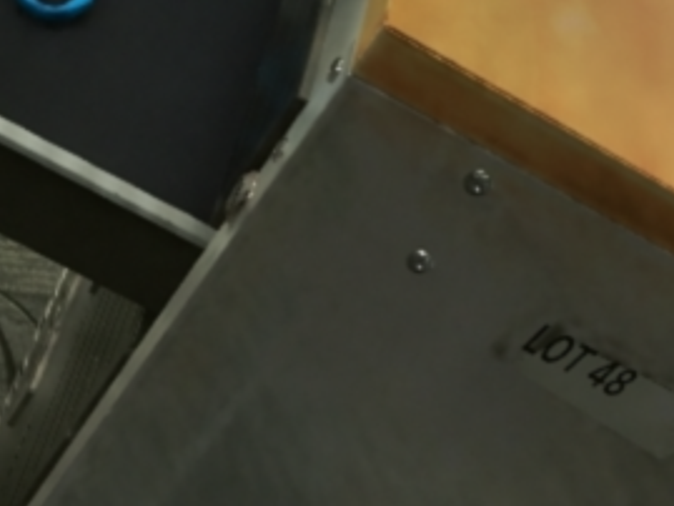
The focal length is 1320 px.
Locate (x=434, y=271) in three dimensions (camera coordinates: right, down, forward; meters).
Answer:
(0.034, 0.007, 0.473)

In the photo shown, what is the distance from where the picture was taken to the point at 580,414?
50.9cm

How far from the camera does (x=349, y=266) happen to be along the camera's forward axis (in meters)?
0.477

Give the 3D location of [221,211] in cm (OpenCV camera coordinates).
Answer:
(-4.4, -1.6, 50.9)

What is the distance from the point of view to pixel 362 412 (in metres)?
0.525

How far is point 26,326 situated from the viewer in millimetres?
1414

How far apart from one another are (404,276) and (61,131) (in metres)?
0.223

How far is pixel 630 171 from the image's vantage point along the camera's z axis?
43.3 cm

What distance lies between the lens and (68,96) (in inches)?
25.25

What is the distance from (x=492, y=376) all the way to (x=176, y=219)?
0.141 meters

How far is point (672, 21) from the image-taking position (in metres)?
0.520

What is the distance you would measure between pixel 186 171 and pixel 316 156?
21.4cm

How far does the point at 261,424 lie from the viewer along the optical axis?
21.21 inches

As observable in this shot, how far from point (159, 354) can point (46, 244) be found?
8.2cm

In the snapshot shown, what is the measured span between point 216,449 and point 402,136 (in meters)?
0.182

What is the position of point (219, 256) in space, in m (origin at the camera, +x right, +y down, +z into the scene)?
(-0.043, 0.001, 0.483)

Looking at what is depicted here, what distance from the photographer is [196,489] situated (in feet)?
1.878
